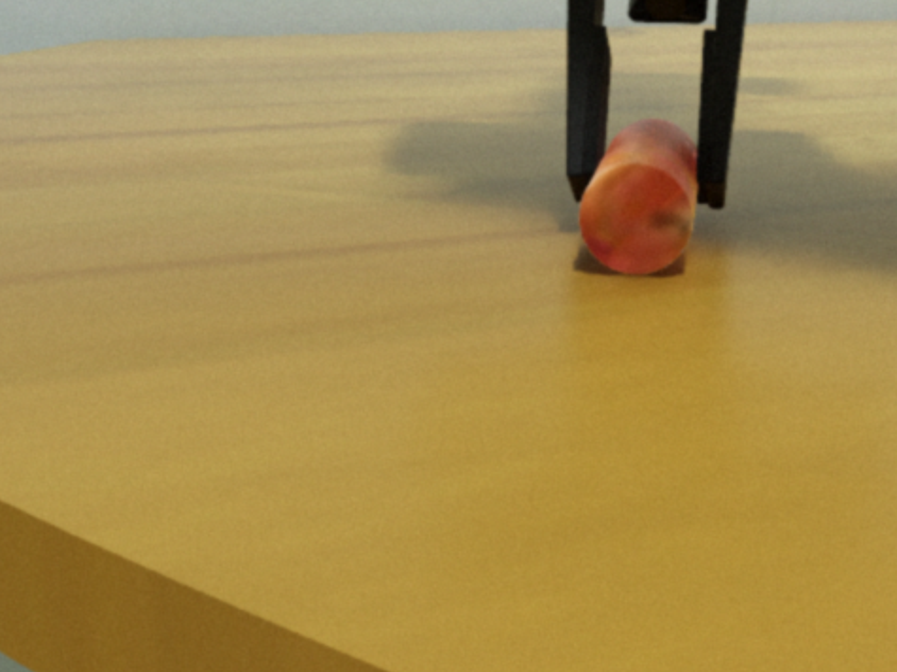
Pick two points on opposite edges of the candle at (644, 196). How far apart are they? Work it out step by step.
Physical size ≈ 2.5 cm
Endpoints: (595, 172), (693, 221)
Apparent size = sqrt((693 - 595)^2 + (221 - 172)^2) = 110 px
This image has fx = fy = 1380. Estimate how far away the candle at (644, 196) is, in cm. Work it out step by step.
Depth = focal length * physical size / apparent size = 1380 * 2.5 / 110 = 31.4 cm
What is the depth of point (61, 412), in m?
0.226
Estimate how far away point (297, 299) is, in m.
0.293
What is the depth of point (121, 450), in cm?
21.1
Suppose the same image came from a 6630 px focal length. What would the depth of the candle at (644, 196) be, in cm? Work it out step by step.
Depth = focal length * physical size / apparent size = 6630 * 2.5 / 110 = 150.7 cm
